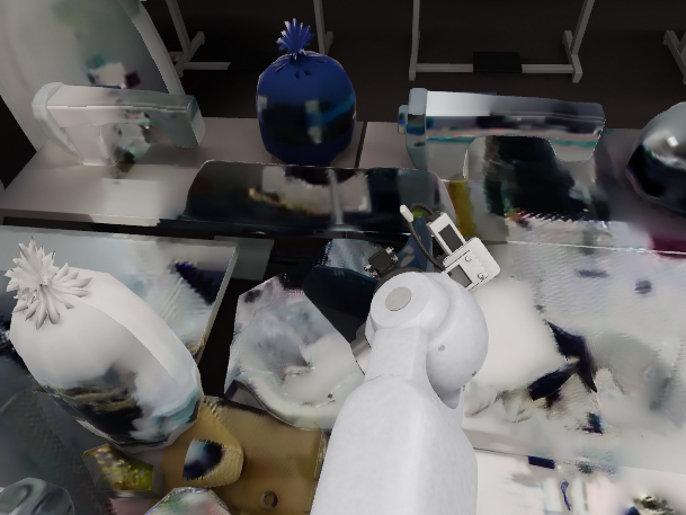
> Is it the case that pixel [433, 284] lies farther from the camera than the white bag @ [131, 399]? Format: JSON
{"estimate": false}
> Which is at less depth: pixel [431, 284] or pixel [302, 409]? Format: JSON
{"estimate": "pixel [431, 284]"}
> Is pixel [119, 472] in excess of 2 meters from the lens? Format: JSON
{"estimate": false}
